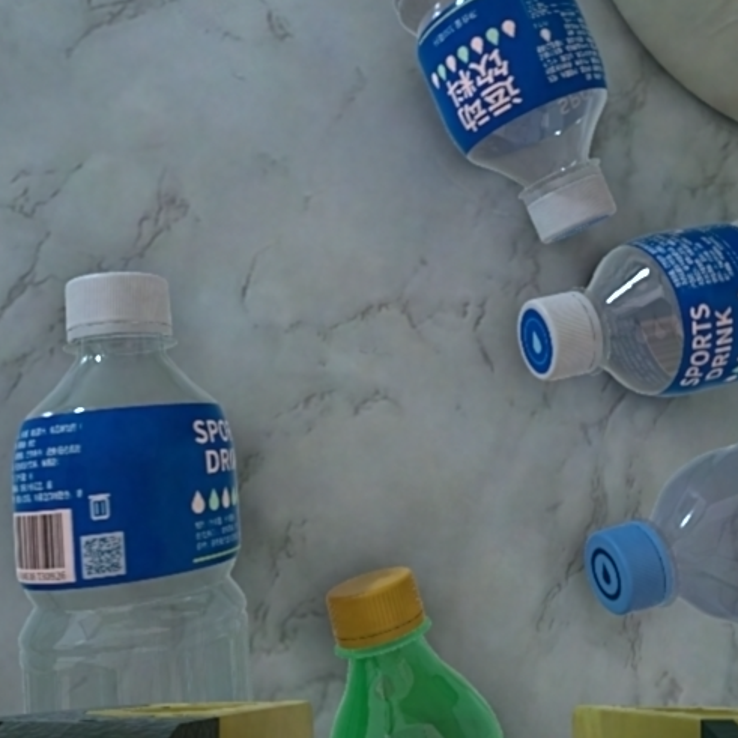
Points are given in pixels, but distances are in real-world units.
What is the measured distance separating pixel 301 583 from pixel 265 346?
0.087m

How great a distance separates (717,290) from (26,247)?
0.241 m

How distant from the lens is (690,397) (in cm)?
33.6

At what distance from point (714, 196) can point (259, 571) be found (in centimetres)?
25.6

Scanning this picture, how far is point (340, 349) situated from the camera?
302 millimetres

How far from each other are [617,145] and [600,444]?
132 millimetres

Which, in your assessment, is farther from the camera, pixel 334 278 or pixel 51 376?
pixel 334 278

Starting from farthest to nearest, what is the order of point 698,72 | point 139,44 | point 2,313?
point 698,72, point 139,44, point 2,313

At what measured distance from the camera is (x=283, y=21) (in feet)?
1.023

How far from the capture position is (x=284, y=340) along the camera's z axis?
298 mm

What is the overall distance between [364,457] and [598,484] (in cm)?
9.9

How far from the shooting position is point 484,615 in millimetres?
304

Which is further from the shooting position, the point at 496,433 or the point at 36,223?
the point at 496,433

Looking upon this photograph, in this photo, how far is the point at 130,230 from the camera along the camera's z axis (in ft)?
0.950

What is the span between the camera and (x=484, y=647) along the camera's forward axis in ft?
0.992

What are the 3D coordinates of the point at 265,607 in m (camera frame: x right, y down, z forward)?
(-0.036, 0.084, 0.286)

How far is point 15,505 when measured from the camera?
231mm

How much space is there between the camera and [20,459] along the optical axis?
0.229m

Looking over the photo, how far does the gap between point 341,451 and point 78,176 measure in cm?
13.7

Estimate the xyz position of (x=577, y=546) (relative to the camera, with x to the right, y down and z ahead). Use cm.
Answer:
(8.4, 7.1, 31.6)

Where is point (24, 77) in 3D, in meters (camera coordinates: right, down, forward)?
(-0.123, -0.105, 0.287)

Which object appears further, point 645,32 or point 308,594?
point 645,32

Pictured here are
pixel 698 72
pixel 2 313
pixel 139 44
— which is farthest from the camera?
pixel 698 72
